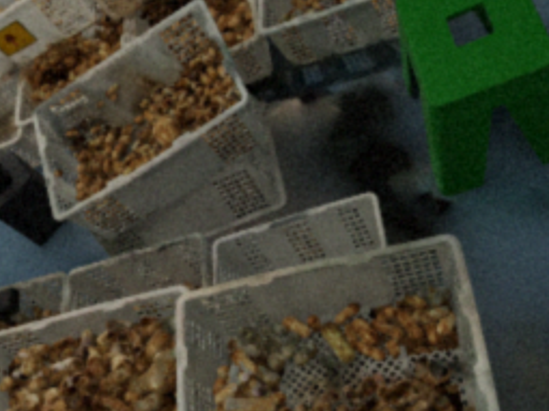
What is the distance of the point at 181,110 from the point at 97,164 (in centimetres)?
22.6

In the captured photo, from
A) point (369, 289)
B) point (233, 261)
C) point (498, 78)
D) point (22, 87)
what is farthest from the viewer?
point (22, 87)

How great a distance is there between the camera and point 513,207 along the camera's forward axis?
1393mm

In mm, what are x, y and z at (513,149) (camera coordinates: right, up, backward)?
(483, 110, -1456)

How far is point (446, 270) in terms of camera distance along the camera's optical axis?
1.137 m

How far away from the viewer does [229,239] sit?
4.647 ft

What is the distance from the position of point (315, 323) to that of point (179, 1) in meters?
1.074

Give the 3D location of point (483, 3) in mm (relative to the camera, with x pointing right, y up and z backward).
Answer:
(381, 366, -1344)

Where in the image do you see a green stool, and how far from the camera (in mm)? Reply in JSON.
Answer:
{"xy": [535, 97], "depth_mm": 1277}

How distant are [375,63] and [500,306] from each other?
0.688m

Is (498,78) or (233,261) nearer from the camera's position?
(498,78)

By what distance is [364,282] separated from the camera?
3.762 ft

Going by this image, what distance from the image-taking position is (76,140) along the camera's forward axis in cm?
164.5

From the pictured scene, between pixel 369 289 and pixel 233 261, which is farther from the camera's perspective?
pixel 233 261

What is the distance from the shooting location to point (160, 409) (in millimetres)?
1153

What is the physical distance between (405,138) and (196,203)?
19.15 inches

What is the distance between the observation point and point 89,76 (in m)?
1.579

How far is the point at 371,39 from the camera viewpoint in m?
1.728
